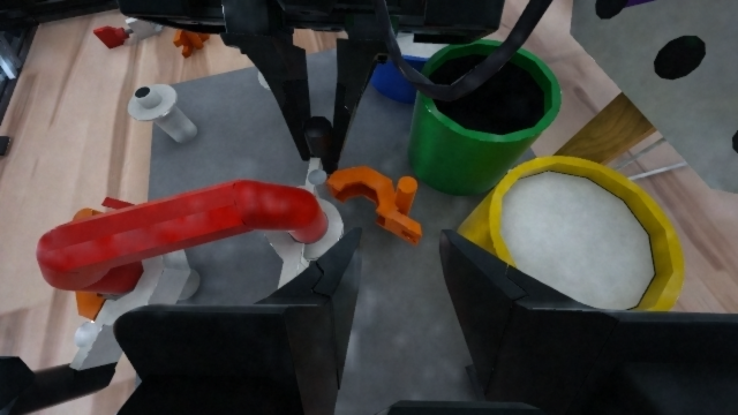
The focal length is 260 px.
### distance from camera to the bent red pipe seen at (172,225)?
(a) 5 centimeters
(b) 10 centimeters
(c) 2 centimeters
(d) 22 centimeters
b

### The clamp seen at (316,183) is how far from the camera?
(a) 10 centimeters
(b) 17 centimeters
b

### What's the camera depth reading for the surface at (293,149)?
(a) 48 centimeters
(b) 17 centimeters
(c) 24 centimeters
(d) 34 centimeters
c

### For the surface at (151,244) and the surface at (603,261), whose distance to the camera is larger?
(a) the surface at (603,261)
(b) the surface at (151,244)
a

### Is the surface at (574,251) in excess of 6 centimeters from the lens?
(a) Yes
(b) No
a

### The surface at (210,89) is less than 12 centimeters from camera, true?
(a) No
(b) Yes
a

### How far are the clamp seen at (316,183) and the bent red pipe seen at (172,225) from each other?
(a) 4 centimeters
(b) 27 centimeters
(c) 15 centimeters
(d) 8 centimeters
d

